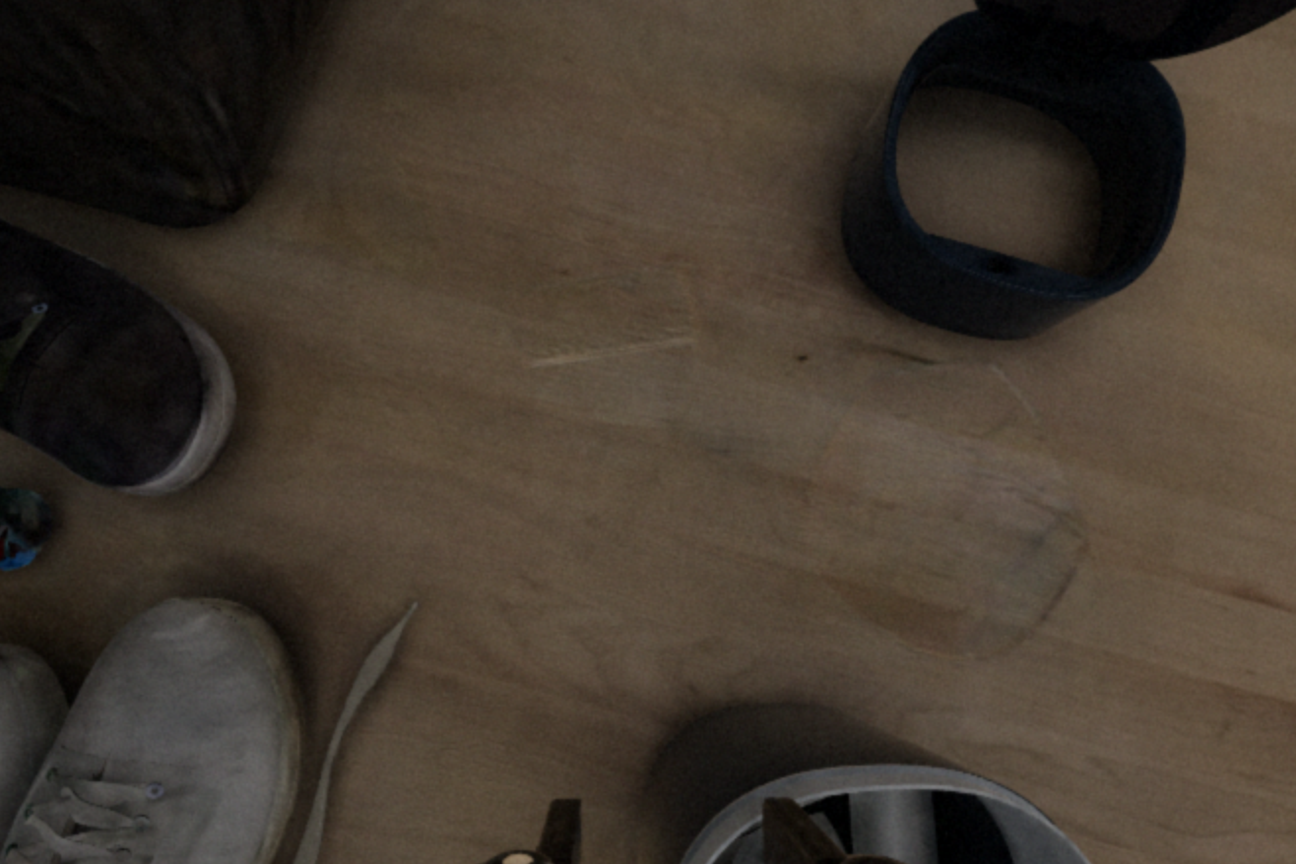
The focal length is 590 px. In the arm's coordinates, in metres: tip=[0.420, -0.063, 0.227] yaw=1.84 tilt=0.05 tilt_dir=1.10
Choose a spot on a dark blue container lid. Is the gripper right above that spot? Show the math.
Dark blue container lid: at (1068, 28)
Spot straight below the gripper: (630, 714)
Gap right in the picture ~ 0.186 m
Gap up in the picture ~ 0.297 m
Picture right, in the arm's axes = (cos(yaw), sin(yaw)) = (cos(1.84), sin(1.84)) = (-0.266, 0.964)
Picture up, in the arm's axes = (-sin(yaw), cos(yaw)) = (-0.964, -0.266)
Move = gap right * picture right + gap up * picture up = 0.186 * (-0.266, 0.964) + 0.297 * (-0.964, -0.266) = (-0.336, 0.100) m
Goal = tip + move = (0.420, -0.063) + (-0.336, 0.100) = (0.084, 0.037) m
Length of the move = sqrt((-0.336)**2 + 0.100**2) = 0.351 m
Lined up (within 0.02 m)? 0.351 >= 0.02, so no
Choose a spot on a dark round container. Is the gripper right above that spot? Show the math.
Dark round container: at (717, 739)
Spot straight below the gripper: (630, 714)
Gap right in the picture ~ 0.031 m
Gap up in the picture ~ -0.001 m
Picture right, in the arm's axes = (cos(yaw), sin(yaw)) = (cos(1.84), sin(1.84)) = (-0.266, 0.964)
Picture up, in the arm's axes = (-sin(yaw), cos(yaw)) = (-0.964, -0.266)
Move = gap right * picture right + gap up * picture up = 0.031 * (-0.266, 0.964) + (-0.001) * (-0.964, -0.266) = (-0.007, 0.030) m
Goal = tip + move = (0.420, -0.063) + (-0.007, 0.030) = (0.413, -0.033) m
Length of the move = sqrt((-0.007)**2 + 0.030**2) = 0.031 m
Lined up (within 0.02 m)? 0.031 >= 0.02, so no
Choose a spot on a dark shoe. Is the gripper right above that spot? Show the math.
Dark shoe: at (32, 349)
Spot straight below the gripper: (630, 714)
Gap right in the picture ~ -0.235 m
Gap up in the picture ~ 0.148 m
Picture right, in the arm's axes = (cos(yaw), sin(yaw)) = (cos(1.84), sin(1.84)) = (-0.266, 0.964)
Picture up, in the arm's axes = (-sin(yaw), cos(yaw)) = (-0.964, -0.266)
Move = gap right * picture right + gap up * picture up = -0.235 * (-0.266, 0.964) + 0.148 * (-0.964, -0.266) = (-0.080, -0.266) m
Goal = tip + move = (0.420, -0.063) + (-0.080, -0.266) = (0.340, -0.329) m
Length of the move = sqrt((-0.080)**2 + (-0.266)**2) = 0.278 m
Lined up (within 0.02 m)? 0.278 >= 0.02, so no
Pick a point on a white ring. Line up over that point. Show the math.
White ring: at (1036, 855)
Spot straight below the gripper: (630, 714)
Gap right in the picture ~ 0.123 m
Gap up in the picture ~ -0.027 m
Picture right, in the arm's axes = (cos(yaw), sin(yaw)) = (cos(1.84), sin(1.84)) = (-0.266, 0.964)
Picture up, in the arm's axes = (-sin(yaw), cos(yaw)) = (-0.964, -0.266)
Move = gap right * picture right + gap up * picture up = 0.123 * (-0.266, 0.964) + (-0.027) * (-0.964, -0.266) = (-0.007, 0.126) m
Goal = tip + move = (0.420, -0.063) + (-0.007, 0.126) = (0.413, 0.063) m
Length of the move = sqrt((-0.007)**2 + 0.126**2) = 0.126 m
Lined up before the move (within 0.02 m)? 0.126 >= 0.02, so no
